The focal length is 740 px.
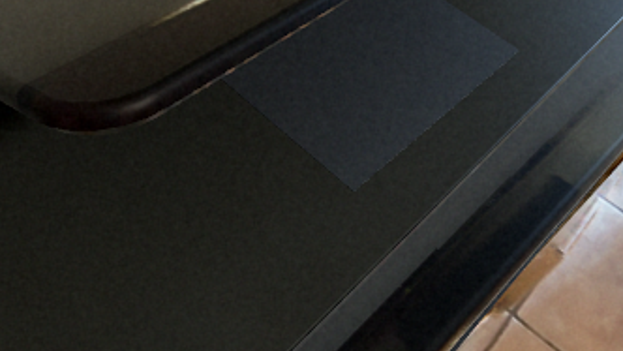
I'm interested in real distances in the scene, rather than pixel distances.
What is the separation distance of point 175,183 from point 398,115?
0.082 meters

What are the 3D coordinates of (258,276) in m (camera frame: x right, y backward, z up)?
(-0.014, -0.195, -0.026)

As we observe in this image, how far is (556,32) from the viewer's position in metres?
0.304

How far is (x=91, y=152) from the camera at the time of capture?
0.669ft

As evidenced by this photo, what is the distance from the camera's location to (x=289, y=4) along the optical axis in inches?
4.22

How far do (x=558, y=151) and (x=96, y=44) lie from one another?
22.7cm

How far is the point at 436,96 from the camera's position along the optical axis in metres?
0.260

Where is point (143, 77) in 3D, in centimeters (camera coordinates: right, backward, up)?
(-2.1, -9.1, 1.2)

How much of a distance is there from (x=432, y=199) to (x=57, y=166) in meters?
0.110

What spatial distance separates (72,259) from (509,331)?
1299 millimetres

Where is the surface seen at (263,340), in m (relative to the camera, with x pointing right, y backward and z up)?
(-0.012, -0.184, -0.040)

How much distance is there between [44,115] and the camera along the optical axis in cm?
8.7

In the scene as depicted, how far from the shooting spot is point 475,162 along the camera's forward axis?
24.5 centimetres

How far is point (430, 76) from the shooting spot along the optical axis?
0.266 m

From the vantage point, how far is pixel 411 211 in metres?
0.224

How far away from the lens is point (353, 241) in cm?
21.1
